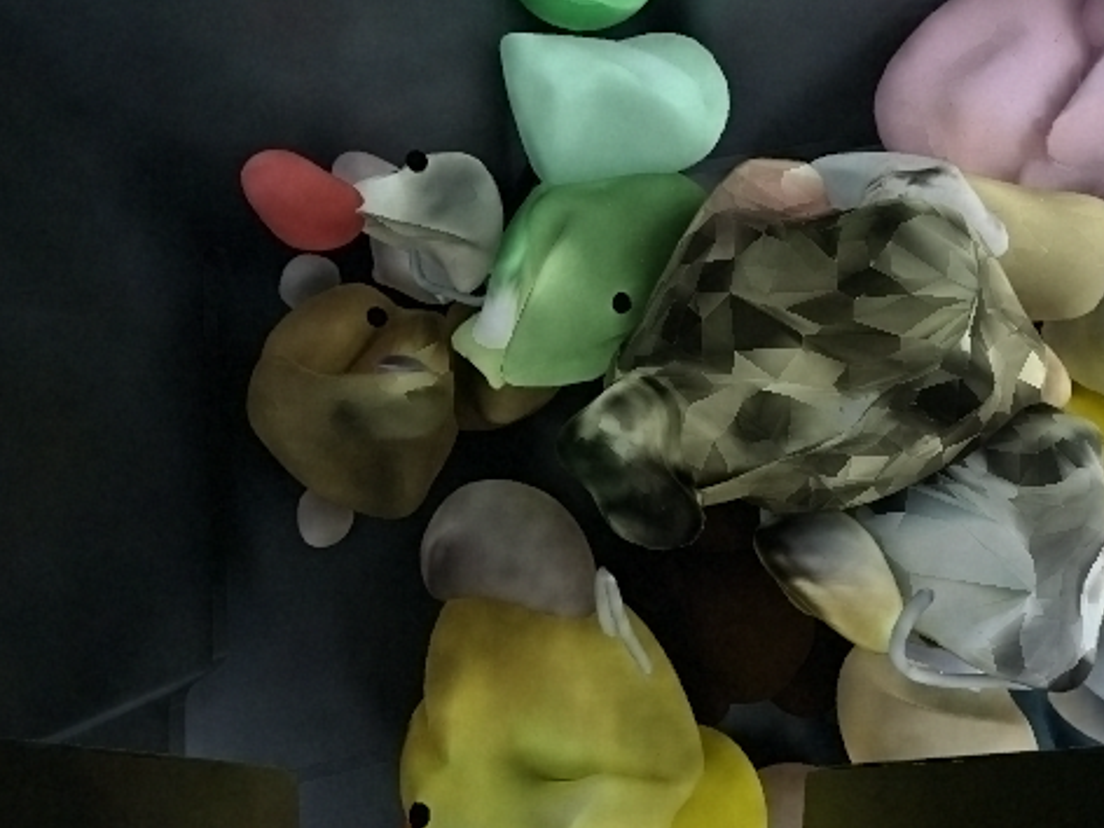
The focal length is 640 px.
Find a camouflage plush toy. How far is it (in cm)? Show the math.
Position in the image: (759, 347)
Edge pixels: (797, 607), (991, 212)
Apparent span = sqrt((991 - 797)^2 + (607 - 212)^2) = 440 px
Real span ≈ 5.1 cm
Depth = focal length * real span / apparent span = 640 * 5.1 / 440 = 7.4 cm
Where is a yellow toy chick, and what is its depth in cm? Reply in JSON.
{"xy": [581, 749], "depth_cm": 8.7}
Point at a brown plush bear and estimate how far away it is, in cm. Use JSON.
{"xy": [333, 396], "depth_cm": 10.5}
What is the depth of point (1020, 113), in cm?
10.1
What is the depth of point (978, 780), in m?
0.053
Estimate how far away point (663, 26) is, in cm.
12.1
